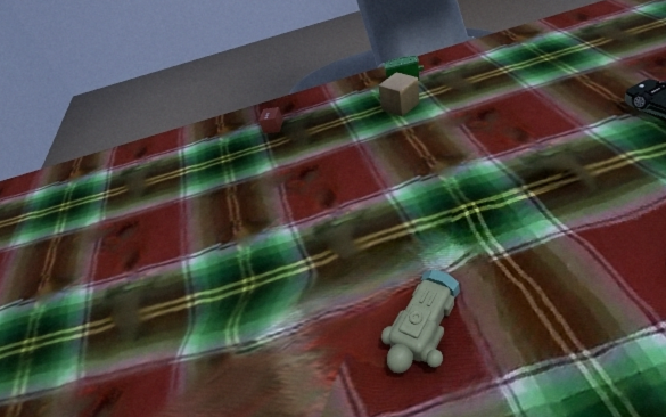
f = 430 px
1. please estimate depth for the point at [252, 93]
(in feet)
5.4 ft
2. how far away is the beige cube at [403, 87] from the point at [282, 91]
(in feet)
4.3 ft
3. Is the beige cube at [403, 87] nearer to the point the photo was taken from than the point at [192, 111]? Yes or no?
yes
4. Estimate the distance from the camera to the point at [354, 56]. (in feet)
3.7 ft
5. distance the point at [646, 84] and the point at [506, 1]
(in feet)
5.6 ft
